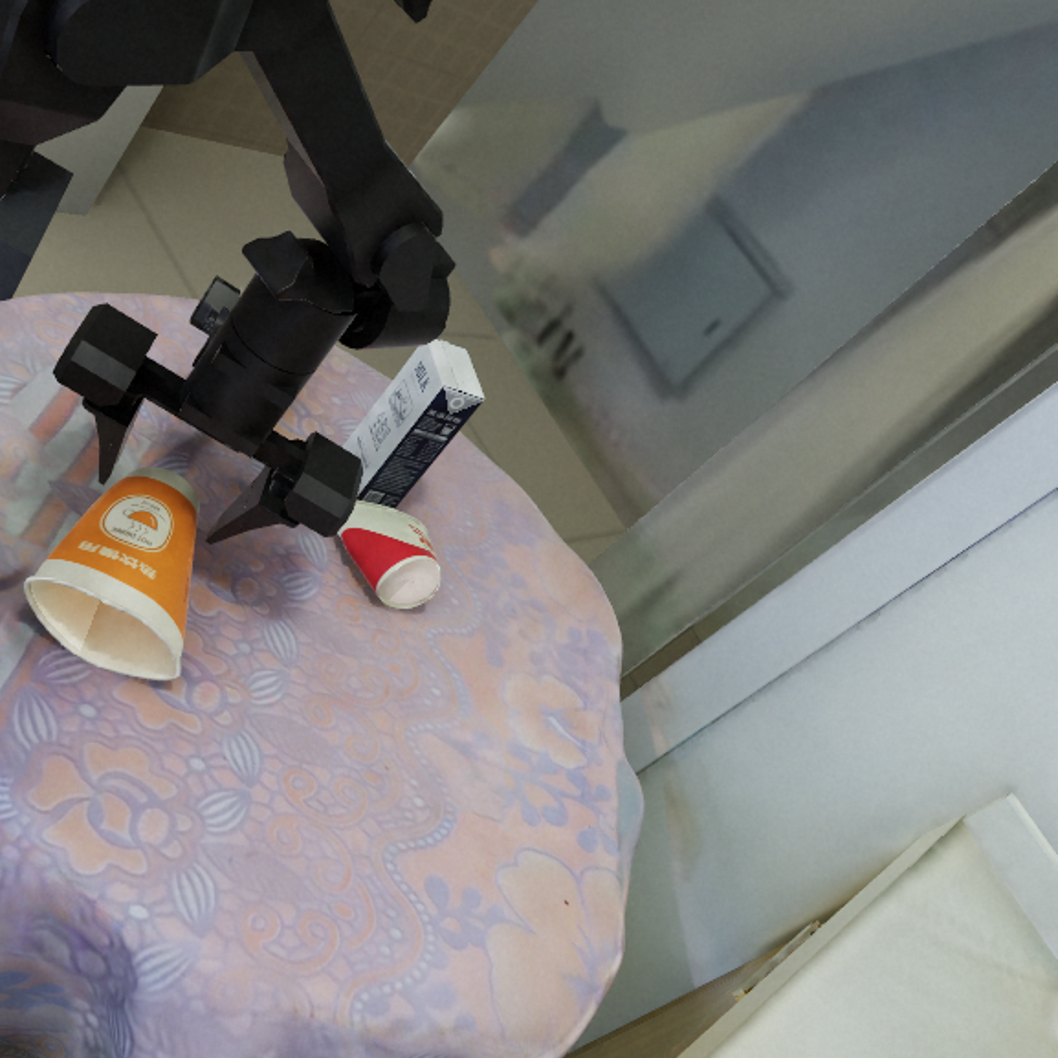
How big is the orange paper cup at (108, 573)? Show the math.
True size ≈ 11.8 cm
Edges: (98, 667), (119, 480)
Size in pixels = √((119 − 98)² + (667 − 480)²) = 188 px
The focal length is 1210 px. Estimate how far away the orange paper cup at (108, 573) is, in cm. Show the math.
Distance from the camera = focal length × true size ÷ size in pixels = 1210 × 11.8 ÷ 188 = 75.9 cm
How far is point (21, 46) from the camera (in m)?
0.37
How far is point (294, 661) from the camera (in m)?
0.81
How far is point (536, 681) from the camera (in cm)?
96.0
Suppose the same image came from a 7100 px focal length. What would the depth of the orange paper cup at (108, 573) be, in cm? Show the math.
Distance from the camera = focal length × true size ÷ size in pixels = 7100 × 11.8 ÷ 188 = 445.6 cm
